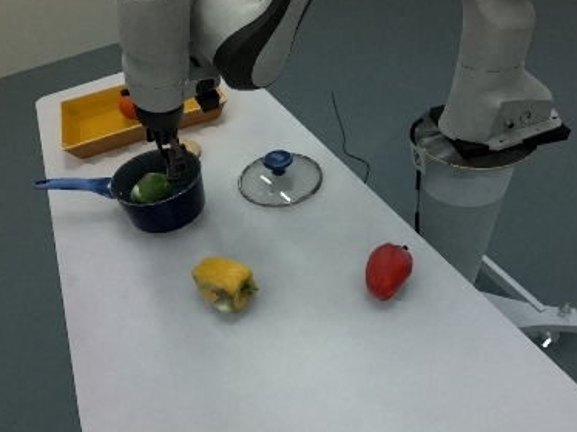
Q: From this photo, how wide is the yellow bell pepper at [233, 276]?
A: 9.7 cm.
Q: Do you know how wide the red bell pepper at [384, 284] is?
A: 6.5 cm.
Q: Which of these two is further from the camera: the yellow bell pepper at [233, 276], the clear glass lid?
A: The clear glass lid.
Q: Please tell me the depth of the red bell pepper at [384, 284] as seen from the camera.
A: 63.8 cm.
Q: Quick question, how long is the clear glass lid?
A: 16.8 cm.
